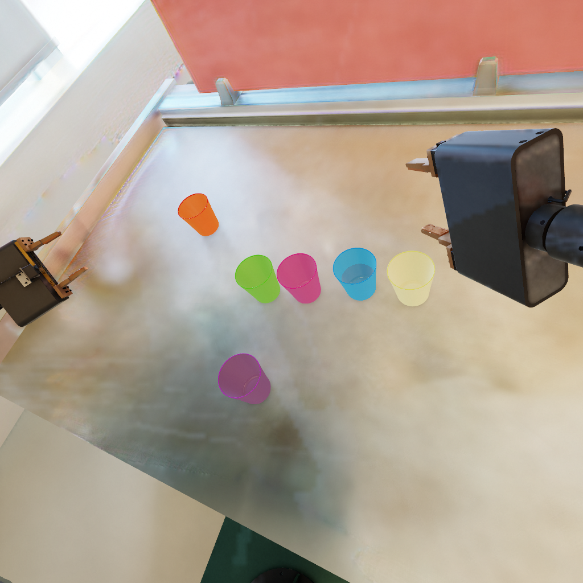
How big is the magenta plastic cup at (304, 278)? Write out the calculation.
Real size: about 10.0 cm
Opposite edges: (284, 259), (320, 293)
Apparent size = sqrt((320 - 284)^2 + (293 - 259)^2) = 50 px
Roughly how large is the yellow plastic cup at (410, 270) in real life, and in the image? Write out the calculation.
Real size: about 9.8 cm
Opposite edges: (402, 252), (425, 300)
Apparent size = sqrt((425 - 402)^2 + (300 - 252)^2) = 53 px
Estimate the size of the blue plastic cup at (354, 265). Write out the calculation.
Real size: about 9.9 cm
Opposite edges: (354, 247), (354, 299)
Apparent size = 299 - 247 = 52 px
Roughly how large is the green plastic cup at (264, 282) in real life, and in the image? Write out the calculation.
Real size: about 10.1 cm
Opposite edges: (242, 260), (277, 295)
Apparent size = sqrt((277 - 242)^2 + (295 - 260)^2) = 49 px
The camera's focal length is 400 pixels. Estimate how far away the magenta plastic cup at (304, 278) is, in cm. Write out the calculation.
Depth = focal length * real size / apparent size = 400 * 10.0 / 50 = 80.0 cm
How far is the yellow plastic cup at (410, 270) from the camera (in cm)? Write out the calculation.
Depth = focal length * real size / apparent size = 400 * 9.8 / 53 = 74.0 cm
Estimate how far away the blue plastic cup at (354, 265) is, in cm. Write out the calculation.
Depth = focal length * real size / apparent size = 400 * 9.9 / 52 = 76.2 cm
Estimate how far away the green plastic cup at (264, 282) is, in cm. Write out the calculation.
Depth = focal length * real size / apparent size = 400 * 10.1 / 49 = 82.4 cm
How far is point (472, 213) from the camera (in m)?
0.348
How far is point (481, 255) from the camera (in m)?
0.365
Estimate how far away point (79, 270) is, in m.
0.766
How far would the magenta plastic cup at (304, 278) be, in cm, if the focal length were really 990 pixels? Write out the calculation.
Depth = focal length * real size / apparent size = 990 * 10.0 / 50 = 198.0 cm
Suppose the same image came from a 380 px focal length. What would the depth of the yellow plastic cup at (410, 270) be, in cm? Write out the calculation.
Depth = focal length * real size / apparent size = 380 * 9.8 / 53 = 70.3 cm
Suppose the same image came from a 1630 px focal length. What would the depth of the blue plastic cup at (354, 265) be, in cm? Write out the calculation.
Depth = focal length * real size / apparent size = 1630 * 9.9 / 52 = 310.3 cm
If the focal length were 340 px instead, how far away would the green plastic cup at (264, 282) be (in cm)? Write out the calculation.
Depth = focal length * real size / apparent size = 340 * 10.1 / 49 = 70.1 cm
